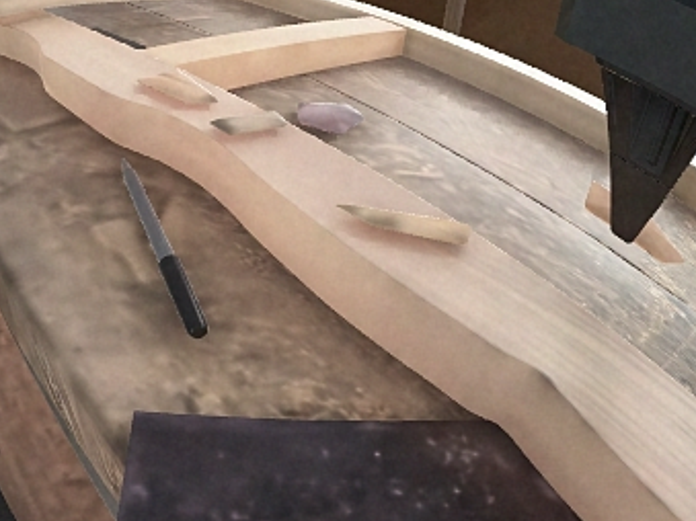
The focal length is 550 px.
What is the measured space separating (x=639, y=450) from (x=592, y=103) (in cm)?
36.9

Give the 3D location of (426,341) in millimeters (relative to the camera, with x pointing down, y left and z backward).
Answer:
(29, -29, -199)

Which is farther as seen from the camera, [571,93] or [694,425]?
[571,93]

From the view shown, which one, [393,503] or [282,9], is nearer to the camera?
[393,503]

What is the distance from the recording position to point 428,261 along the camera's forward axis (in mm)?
211

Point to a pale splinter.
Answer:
(452, 230)

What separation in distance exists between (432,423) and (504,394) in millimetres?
27

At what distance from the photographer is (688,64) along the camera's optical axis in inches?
4.48

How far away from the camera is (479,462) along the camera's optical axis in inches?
7.11

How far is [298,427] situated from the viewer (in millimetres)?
176

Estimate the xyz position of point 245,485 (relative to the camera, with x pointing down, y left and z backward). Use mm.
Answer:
(68, 28, -154)

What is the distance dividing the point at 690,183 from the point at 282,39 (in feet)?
1.174

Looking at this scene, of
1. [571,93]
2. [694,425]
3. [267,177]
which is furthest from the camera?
[571,93]

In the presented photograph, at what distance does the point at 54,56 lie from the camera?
328 millimetres

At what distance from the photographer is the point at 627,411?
0.171m

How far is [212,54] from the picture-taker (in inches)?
14.58

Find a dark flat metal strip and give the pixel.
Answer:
[185,464]

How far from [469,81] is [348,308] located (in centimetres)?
36.9

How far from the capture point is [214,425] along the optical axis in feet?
0.553
